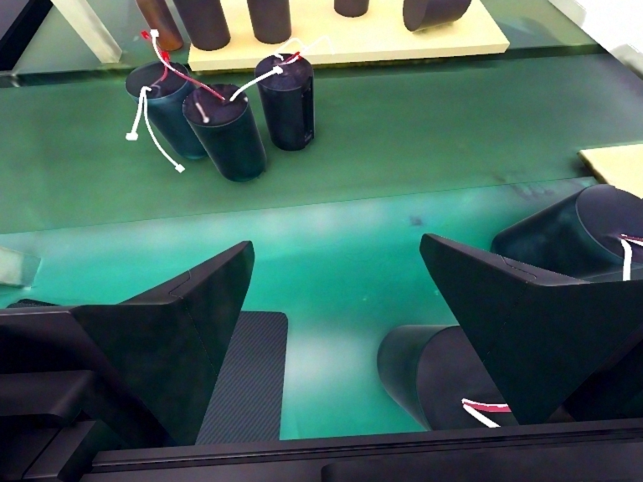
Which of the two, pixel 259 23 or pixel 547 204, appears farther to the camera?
pixel 259 23

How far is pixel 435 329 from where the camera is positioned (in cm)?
15.5

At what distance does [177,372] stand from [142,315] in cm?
2.1

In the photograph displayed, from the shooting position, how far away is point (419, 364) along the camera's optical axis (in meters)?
0.139

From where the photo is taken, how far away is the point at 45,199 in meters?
0.315

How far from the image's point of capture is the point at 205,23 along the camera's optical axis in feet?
1.182

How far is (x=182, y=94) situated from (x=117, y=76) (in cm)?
29.1

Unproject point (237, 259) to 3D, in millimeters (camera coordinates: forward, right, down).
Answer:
(88, -34, 8)

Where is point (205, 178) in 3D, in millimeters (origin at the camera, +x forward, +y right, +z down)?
(333, -180, -97)

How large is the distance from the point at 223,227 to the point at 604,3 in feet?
2.981

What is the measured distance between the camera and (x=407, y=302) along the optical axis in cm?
25.0

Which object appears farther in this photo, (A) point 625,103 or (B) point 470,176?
(A) point 625,103

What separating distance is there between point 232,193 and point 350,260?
0.203m

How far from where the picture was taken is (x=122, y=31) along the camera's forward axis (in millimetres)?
440

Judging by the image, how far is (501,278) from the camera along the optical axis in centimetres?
6.7

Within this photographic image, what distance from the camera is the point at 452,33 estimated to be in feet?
1.403

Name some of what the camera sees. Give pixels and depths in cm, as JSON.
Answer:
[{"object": "black cylinder", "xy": [226, 125], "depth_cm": 24.2}]

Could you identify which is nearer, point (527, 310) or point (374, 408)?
point (527, 310)
